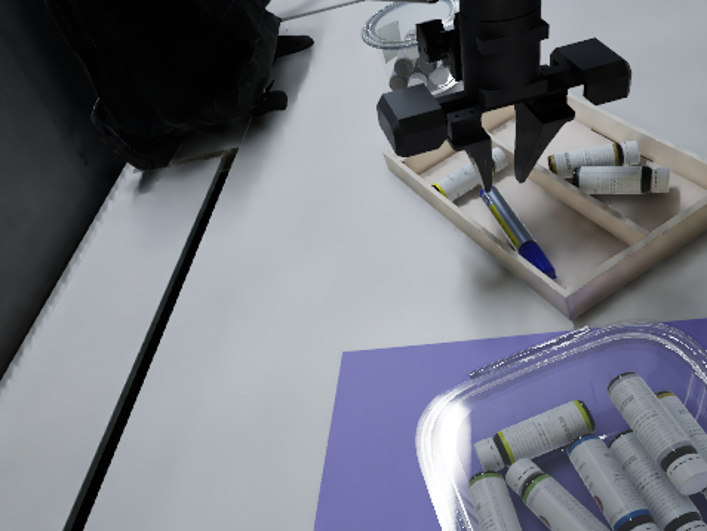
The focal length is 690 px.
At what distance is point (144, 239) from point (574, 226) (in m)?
0.47

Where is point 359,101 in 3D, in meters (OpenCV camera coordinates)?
(0.007, -0.205, 0.862)

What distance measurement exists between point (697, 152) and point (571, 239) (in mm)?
149

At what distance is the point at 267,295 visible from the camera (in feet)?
2.16

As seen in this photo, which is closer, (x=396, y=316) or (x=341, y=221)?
(x=396, y=316)

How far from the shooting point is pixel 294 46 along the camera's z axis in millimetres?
1015

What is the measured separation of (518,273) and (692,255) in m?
0.13

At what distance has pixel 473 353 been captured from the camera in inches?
21.09

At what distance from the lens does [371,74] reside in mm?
901

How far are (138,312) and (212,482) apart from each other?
0.785 ft

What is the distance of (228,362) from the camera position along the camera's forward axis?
0.61 m

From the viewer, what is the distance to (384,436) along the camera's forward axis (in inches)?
20.00

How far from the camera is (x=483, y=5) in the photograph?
46.0 centimetres

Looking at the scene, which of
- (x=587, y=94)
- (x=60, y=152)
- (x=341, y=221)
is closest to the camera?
(x=587, y=94)

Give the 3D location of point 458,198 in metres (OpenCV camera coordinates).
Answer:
(0.102, -0.066, 0.671)

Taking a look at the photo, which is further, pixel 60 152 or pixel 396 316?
pixel 60 152

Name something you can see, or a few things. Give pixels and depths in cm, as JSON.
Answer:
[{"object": "black backpack", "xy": [174, 34], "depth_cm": 79.7}, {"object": "blue marker", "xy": [506, 214], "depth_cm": 60.7}]

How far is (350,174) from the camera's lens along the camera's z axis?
0.76 metres
